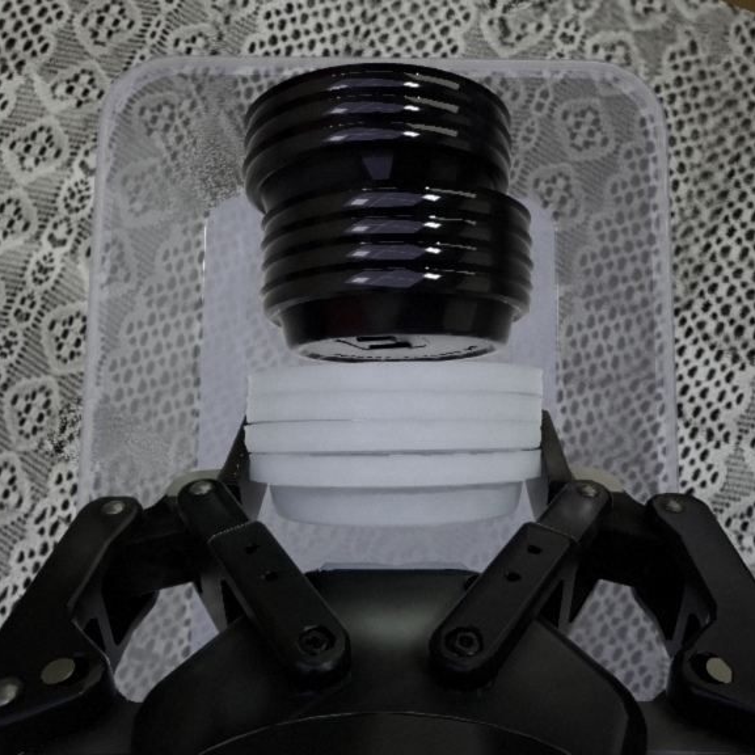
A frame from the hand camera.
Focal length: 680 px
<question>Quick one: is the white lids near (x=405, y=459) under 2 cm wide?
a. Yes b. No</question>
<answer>b.</answer>
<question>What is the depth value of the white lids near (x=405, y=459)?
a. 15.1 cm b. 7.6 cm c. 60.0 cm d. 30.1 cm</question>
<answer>a.</answer>
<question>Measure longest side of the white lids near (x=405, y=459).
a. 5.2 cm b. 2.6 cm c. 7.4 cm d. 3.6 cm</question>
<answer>c.</answer>
